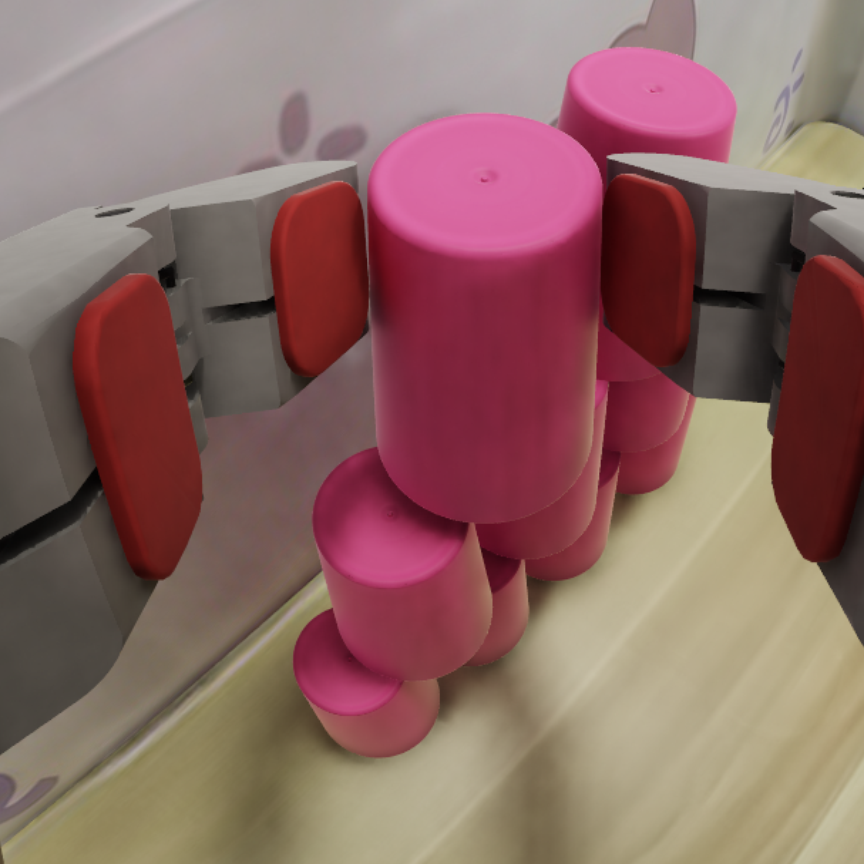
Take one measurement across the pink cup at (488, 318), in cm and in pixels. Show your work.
True span ≈ 4.6 cm
Opposite edges: (370, 318), (598, 318)
Apparent span = 598 − 370 = 228 px
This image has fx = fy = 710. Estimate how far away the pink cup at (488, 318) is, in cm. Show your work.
Depth = focal length × true span / apparent span = 710 × 4.6 / 228 = 14.3 cm
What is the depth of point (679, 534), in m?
0.365
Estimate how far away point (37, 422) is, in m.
0.050
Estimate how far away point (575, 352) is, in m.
0.142
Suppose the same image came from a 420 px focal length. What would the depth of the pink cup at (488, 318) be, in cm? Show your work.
Depth = focal length × true span / apparent span = 420 × 4.6 / 228 = 8.5 cm
